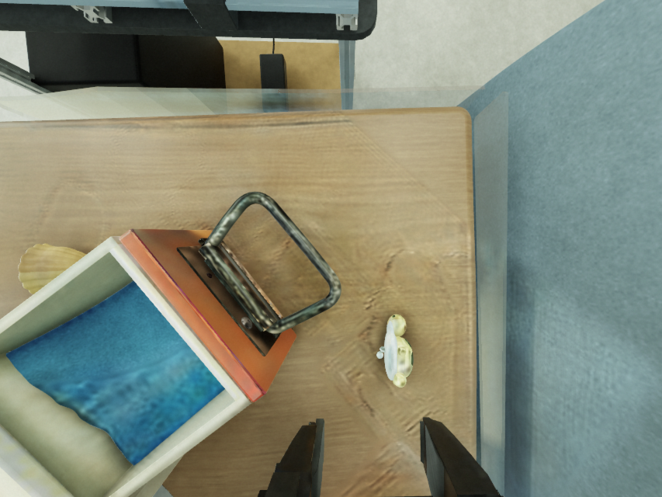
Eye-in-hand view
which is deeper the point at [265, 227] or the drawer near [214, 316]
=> The point at [265, 227].
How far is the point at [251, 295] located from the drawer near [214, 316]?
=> ~30 mm.
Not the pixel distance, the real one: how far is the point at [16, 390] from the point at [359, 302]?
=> ~210 mm.
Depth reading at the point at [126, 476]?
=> ~164 mm.
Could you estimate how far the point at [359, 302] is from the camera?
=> ~221 mm.
